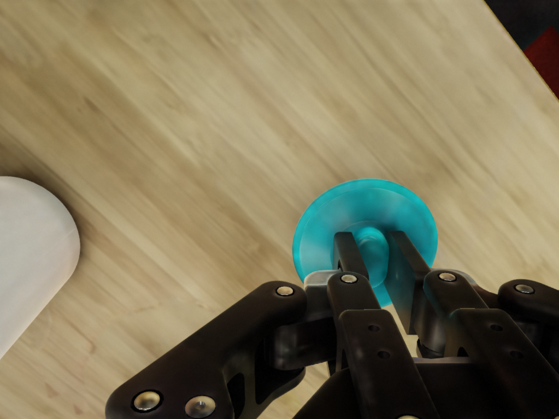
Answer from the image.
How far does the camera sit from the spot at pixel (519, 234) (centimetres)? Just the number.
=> 22.4
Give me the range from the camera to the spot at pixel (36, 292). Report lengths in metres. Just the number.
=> 0.183
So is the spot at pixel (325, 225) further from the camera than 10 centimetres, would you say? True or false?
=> True.
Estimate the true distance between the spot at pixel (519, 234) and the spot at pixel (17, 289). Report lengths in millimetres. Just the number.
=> 224
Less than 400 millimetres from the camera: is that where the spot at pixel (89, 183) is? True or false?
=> True.
